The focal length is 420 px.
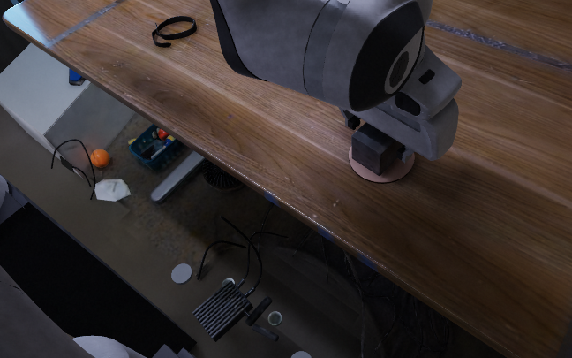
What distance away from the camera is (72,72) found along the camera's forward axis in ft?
5.761

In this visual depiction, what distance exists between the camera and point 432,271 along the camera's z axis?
521 mm

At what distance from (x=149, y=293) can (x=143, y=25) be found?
95.0 centimetres

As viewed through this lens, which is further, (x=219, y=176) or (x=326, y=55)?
(x=219, y=176)

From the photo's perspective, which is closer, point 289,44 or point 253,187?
point 289,44

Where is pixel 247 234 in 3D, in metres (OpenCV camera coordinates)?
(-0.141, 0.206, 1.577)

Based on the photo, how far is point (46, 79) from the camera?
179.1 cm

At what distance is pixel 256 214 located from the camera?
5.321 ft

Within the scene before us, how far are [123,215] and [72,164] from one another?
1.017ft

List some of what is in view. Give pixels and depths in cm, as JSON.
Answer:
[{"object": "pink round coaster", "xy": [390, 173], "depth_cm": 60.6}]

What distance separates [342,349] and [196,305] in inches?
20.06

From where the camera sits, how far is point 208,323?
1056 millimetres

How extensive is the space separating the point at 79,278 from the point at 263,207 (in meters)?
0.861

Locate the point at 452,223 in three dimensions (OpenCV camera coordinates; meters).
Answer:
(0.222, 0.059, 0.554)

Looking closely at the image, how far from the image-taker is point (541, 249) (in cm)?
51.7

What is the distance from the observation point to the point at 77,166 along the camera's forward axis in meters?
1.789

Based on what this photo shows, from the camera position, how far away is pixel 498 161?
598 millimetres

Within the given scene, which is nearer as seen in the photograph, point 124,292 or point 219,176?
point 124,292
